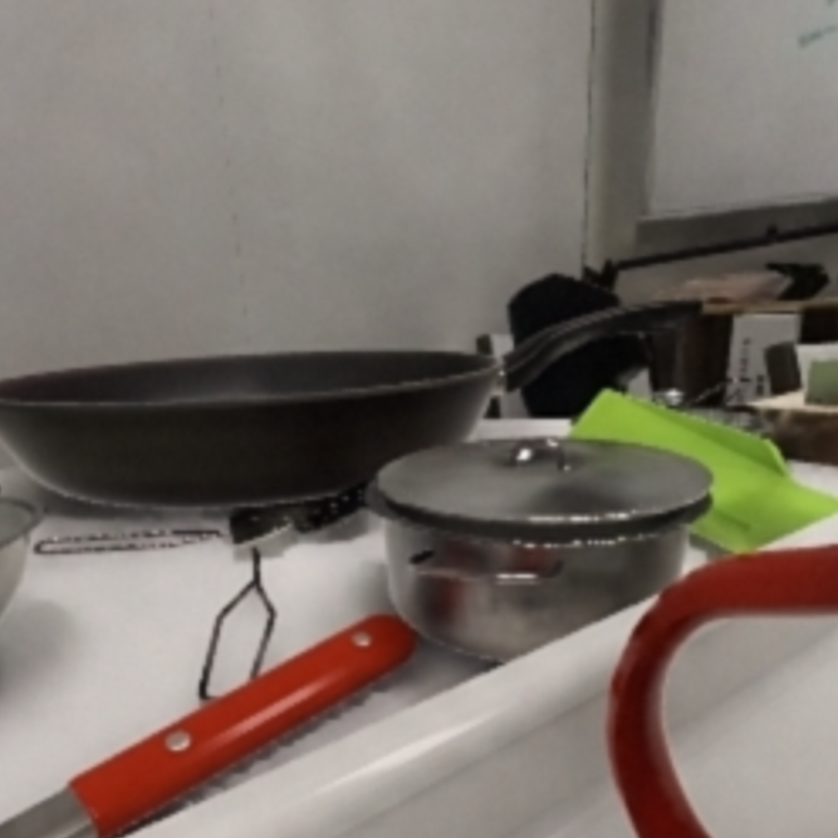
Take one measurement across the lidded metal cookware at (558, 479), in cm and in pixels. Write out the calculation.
Physical span ~ 9.6 cm
Edge pixels: (379, 479), (712, 479)
Span in pixels = 712 - 379 = 333 px
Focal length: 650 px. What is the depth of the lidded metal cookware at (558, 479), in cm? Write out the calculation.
Distance = focal length * physical span / span in pixels = 650 * 9.6 / 333 = 18.7 cm
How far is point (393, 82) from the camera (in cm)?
118.1
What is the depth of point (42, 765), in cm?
14.0
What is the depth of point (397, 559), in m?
0.18
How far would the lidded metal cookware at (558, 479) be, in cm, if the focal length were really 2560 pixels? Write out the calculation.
Distance = focal length * physical span / span in pixels = 2560 * 9.6 / 333 = 73.8 cm
